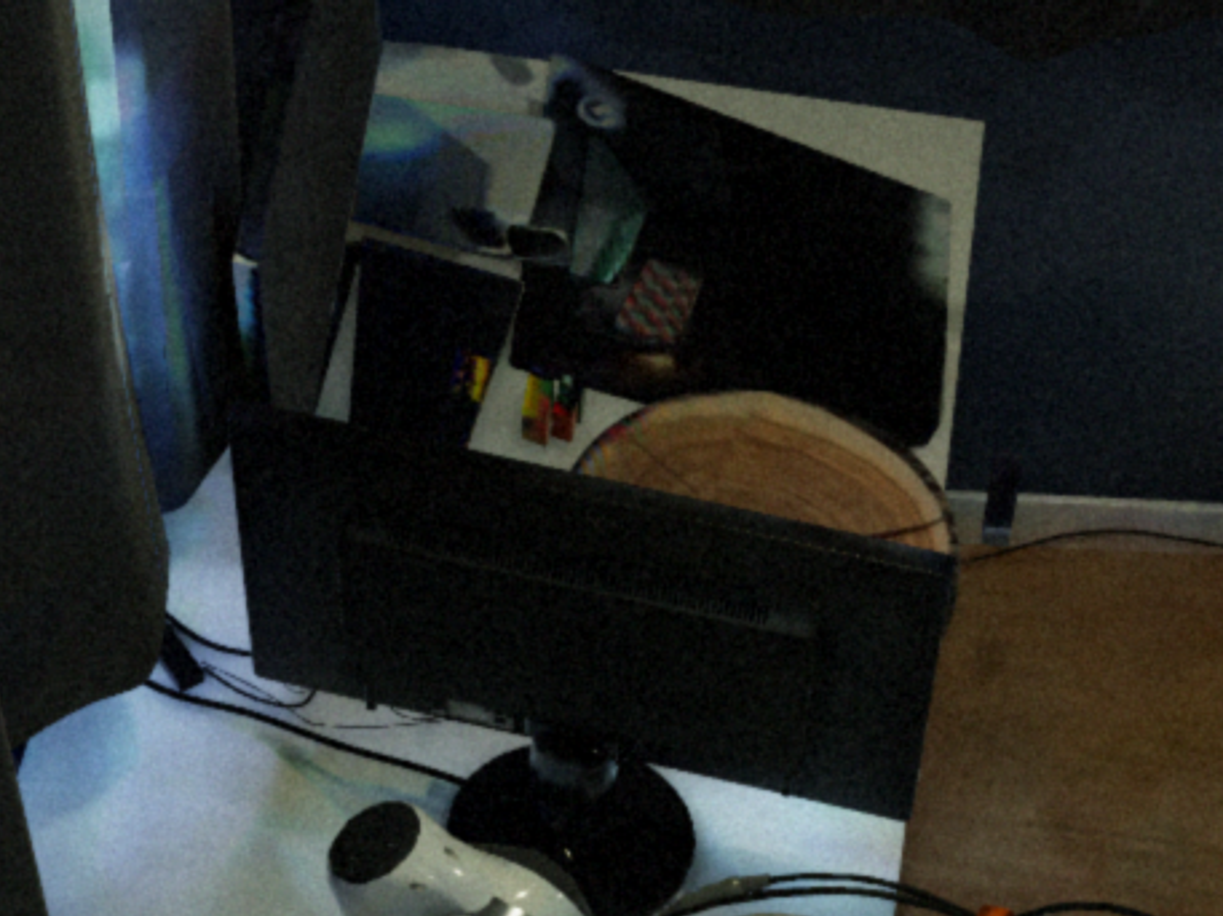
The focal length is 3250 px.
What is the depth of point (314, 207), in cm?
289.4
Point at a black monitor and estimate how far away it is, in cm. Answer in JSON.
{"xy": [335, 609], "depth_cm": 260.4}
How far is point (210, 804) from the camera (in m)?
2.756
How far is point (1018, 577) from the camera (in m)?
3.953
